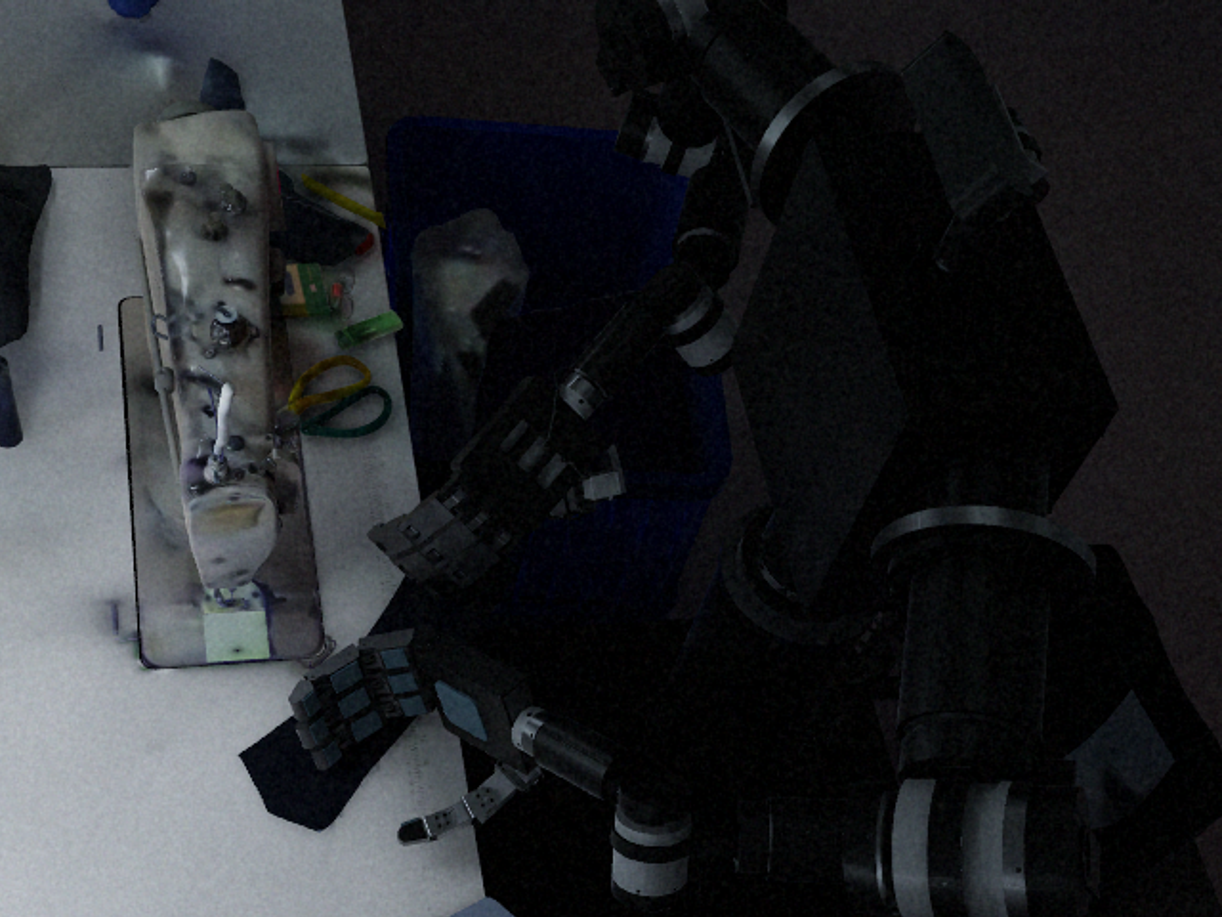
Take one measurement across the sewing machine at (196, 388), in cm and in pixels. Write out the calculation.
Real size ≈ 17.7 cm
Opposite edges: (127, 394), (291, 382)
Apparent size = √((291 - 127)² + (394 - 382)²) = 164 px
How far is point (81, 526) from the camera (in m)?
1.883
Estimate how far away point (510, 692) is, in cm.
164.4
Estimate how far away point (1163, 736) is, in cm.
213.8
